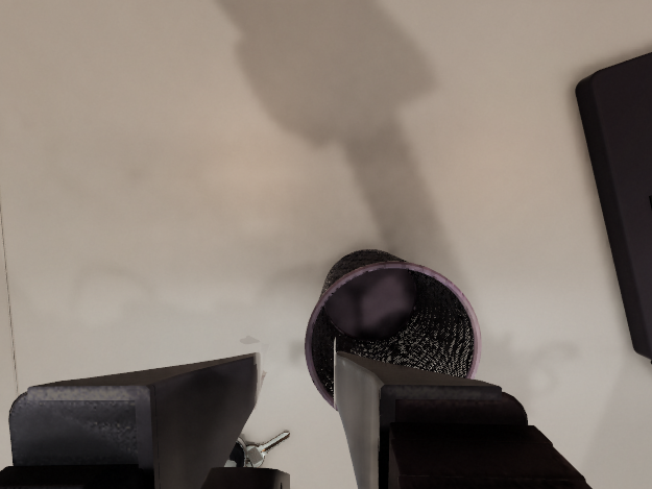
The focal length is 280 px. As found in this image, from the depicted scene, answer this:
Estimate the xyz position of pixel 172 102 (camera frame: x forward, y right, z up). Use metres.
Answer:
(0.232, -0.125, 0.116)

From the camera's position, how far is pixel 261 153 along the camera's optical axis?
0.234 m

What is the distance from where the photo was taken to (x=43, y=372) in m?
0.259

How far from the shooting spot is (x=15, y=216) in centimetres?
24.5

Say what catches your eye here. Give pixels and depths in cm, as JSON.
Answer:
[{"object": "mesh pen pot", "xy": [347, 312], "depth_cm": 24.2}]

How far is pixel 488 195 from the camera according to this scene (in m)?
0.232

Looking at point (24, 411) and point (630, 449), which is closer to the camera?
point (24, 411)

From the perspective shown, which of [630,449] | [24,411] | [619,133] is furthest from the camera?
[630,449]

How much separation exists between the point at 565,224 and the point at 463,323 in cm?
15.6

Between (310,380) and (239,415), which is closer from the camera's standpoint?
(239,415)

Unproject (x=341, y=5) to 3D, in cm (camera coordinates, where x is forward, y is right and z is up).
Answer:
(22.1, 1.2, 18.5)

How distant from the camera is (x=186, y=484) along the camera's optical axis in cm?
6.9

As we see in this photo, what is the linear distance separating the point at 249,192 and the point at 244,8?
142 mm

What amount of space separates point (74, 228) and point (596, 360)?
46.5 centimetres

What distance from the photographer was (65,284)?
0.821ft

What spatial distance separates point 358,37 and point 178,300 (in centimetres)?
26.4

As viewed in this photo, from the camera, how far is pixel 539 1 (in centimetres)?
21.6

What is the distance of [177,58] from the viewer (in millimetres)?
228
